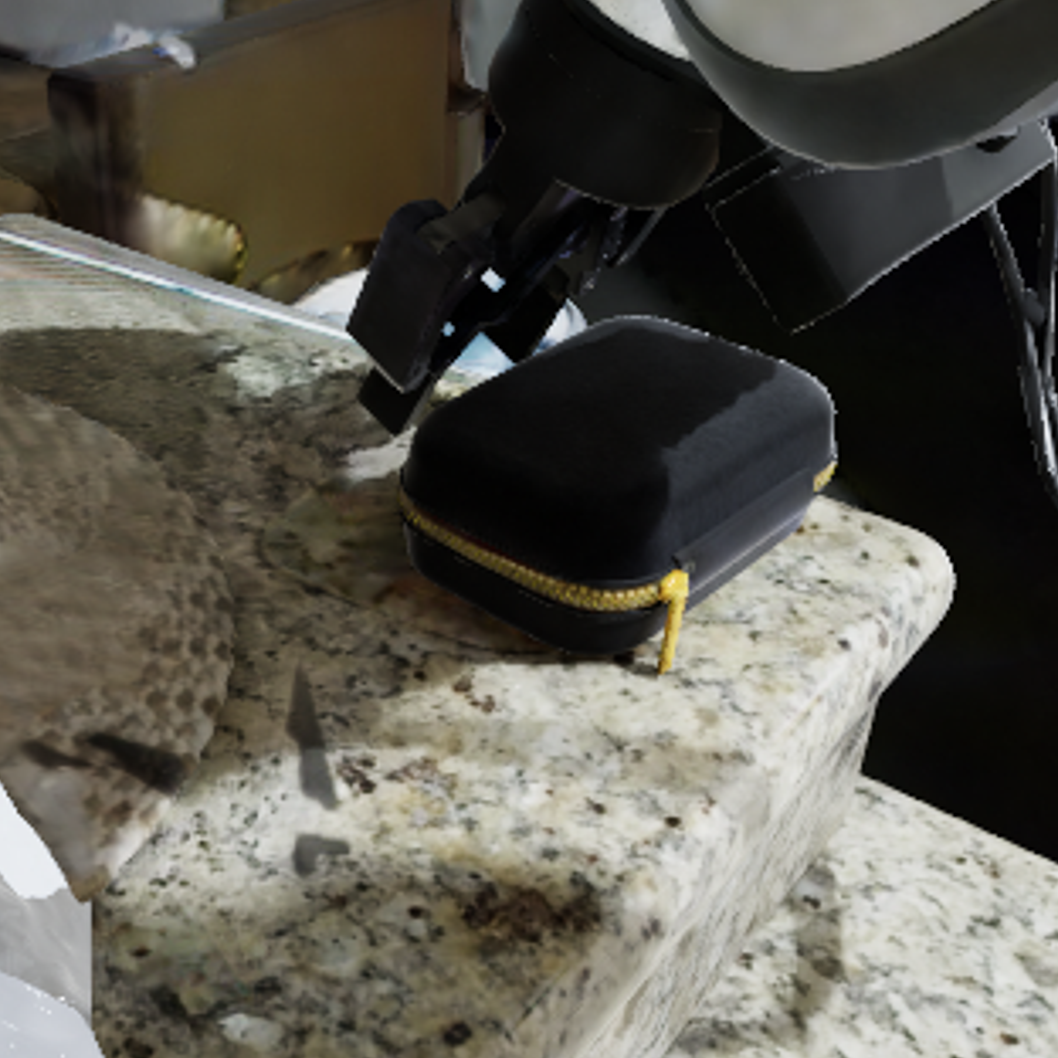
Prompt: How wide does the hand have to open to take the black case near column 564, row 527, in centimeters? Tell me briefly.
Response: Approximately 11.5 cm.

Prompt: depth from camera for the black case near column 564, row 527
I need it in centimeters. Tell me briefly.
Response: Estimated at 45.6 cm.

